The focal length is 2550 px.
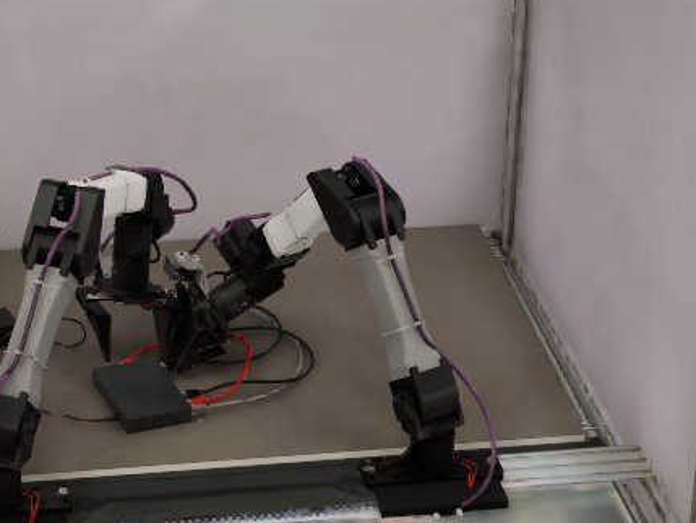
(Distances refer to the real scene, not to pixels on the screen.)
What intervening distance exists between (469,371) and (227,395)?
0.377 meters

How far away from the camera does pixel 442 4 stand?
163.58 inches

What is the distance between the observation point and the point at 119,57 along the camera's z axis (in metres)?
4.089

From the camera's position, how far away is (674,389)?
11.640ft

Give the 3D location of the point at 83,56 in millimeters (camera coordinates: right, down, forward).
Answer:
(-424, -329, 4076)

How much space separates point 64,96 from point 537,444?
984mm

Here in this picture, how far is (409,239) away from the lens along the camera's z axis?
428.1 cm

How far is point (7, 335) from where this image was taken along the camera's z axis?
383.1 cm

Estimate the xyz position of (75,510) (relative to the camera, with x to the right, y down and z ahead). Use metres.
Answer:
(-0.375, 0.343, 3.500)

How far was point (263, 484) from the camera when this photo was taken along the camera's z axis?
357.5 centimetres

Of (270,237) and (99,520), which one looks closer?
(99,520)

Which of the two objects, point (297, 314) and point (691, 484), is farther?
point (297, 314)

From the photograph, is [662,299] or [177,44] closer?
[662,299]

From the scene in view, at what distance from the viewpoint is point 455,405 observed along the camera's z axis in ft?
11.725

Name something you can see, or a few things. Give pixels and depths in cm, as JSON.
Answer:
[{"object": "network switch", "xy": [141, 405], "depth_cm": 371.4}]

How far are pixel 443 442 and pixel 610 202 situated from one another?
1.603 ft

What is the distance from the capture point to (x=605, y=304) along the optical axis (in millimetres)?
3850

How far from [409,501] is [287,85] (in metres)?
0.907
